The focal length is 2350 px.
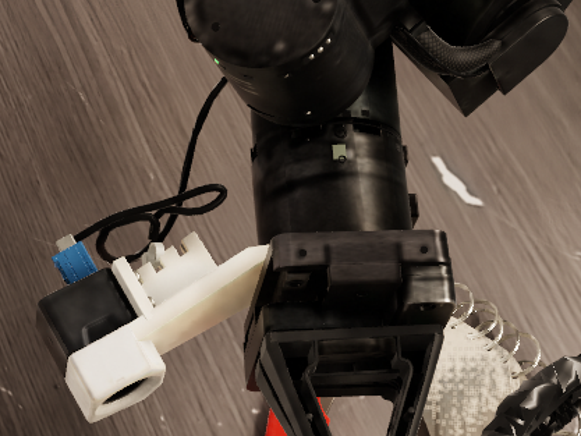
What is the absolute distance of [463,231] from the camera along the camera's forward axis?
1.11 metres

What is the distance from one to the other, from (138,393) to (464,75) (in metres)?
0.17

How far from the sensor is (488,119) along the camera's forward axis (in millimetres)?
1158

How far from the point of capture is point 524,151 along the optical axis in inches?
45.21

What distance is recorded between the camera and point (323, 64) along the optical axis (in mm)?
853

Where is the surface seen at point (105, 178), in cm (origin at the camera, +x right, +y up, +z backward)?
(-8.7, 1.8, -110.4)

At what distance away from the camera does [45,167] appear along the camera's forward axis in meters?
1.10

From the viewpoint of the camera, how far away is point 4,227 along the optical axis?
3.539 feet

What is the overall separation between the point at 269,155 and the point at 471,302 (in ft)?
0.66

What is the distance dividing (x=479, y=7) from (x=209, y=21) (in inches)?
4.50

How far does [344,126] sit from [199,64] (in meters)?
0.27

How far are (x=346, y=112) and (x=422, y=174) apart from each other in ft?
0.78

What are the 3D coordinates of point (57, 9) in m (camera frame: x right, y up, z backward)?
(-0.116, 0.104, -1.164)

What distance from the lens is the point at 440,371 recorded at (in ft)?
3.45

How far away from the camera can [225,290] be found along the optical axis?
34.64 inches

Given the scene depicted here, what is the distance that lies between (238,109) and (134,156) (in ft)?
0.20

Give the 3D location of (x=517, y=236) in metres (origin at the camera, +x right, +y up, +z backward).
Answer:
(0.108, -0.009, -1.116)

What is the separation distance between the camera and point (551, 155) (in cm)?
114.9
